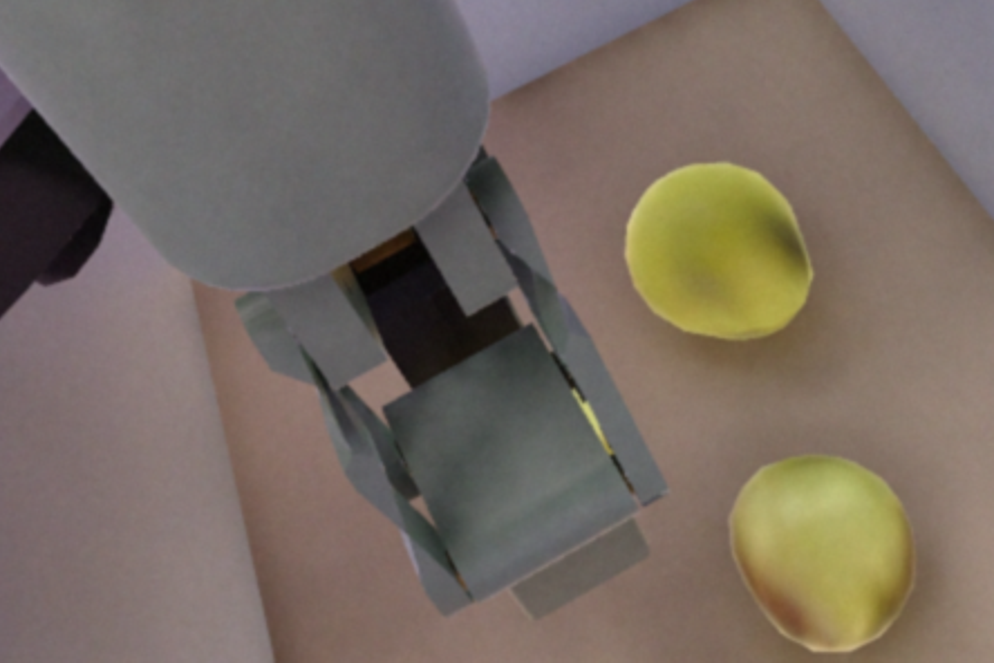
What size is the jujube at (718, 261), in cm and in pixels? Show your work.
Physical size ≈ 3.7 cm
Edges: (691, 166), (740, 337)
Size in the image = sqrt((740 - 691)^2 + (337 - 166)^2) = 178 px
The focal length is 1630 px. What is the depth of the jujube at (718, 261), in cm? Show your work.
Distance = focal length * physical size / size in the image = 1630 * 3.7 / 178 = 33.9 cm
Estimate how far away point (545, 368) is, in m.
0.217
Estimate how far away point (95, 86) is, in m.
0.141
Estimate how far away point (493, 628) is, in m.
0.328
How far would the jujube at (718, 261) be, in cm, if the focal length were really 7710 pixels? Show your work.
Distance = focal length * physical size / size in the image = 7710 * 3.7 / 178 = 160.3 cm
